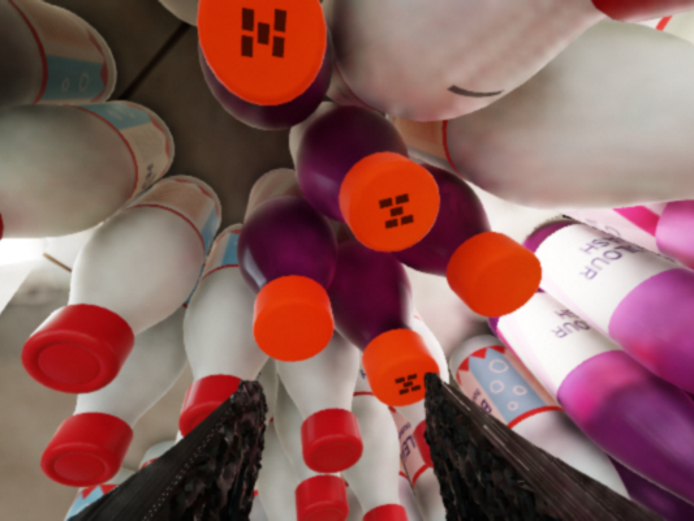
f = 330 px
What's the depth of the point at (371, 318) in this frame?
6.0 inches
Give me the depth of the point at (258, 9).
2.8 inches
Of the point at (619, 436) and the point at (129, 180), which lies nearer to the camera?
the point at (129, 180)
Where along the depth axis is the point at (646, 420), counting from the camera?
8.7 inches
